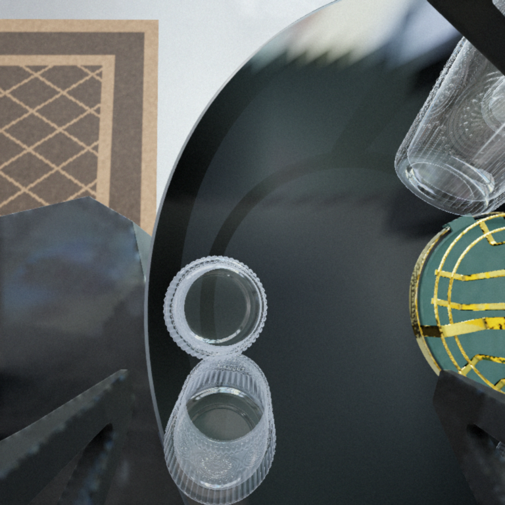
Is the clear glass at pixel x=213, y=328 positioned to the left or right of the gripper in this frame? Looks like left.
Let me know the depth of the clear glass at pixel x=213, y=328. The camera is 18.7 cm from the clear glass at pixel x=213, y=328.
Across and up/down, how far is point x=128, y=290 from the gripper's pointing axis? The in-plane displacement from the gripper axis to point x=128, y=290 amounts to 20.9 cm left and 14.7 cm down.
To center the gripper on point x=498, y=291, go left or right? Easy: right.
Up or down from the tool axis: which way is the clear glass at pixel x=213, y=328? In the gripper's frame, pointing straight at the clear glass at pixel x=213, y=328 requires the gripper to move down.
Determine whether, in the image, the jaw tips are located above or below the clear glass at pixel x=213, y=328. In the image, the jaw tips are below the clear glass at pixel x=213, y=328.
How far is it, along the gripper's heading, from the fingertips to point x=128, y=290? 34.7 cm more.
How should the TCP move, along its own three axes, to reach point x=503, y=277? Measured from the fingertips in the gripper frame, point x=503, y=277 lies 24.5 cm right, 5.4 cm down and 19.7 cm forward.
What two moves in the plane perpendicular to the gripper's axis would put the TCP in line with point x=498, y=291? The alignment correction needed for point x=498, y=291 in the end effector's frame is 23.8 cm right and 6.6 cm down.
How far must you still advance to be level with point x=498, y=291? 19.0 cm along the approach axis.
